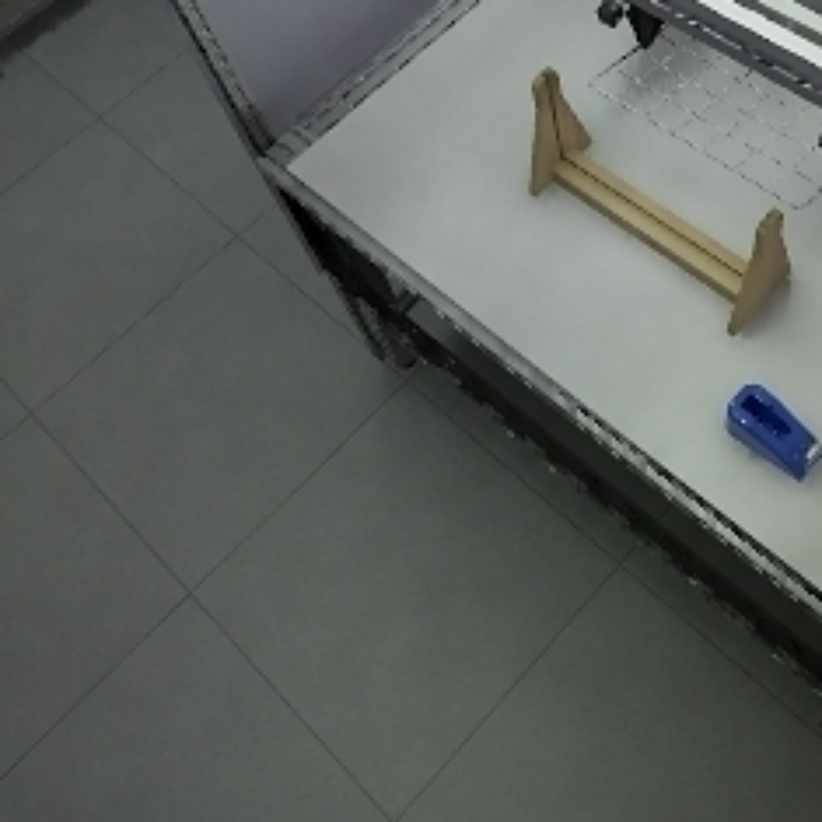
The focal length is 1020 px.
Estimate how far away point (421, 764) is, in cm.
180.2
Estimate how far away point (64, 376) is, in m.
2.293
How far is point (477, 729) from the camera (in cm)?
181.9
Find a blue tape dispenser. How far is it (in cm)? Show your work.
Pixel: (764, 411)
Edges: (732, 398), (814, 467)
Apparent size = √((814 − 732)² + (467 − 398)²) = 107 px
True size ≈ 12.0 cm
Depth = focal length × true size / apparent size = 1020 × 12.0 / 107 = 114.4 cm
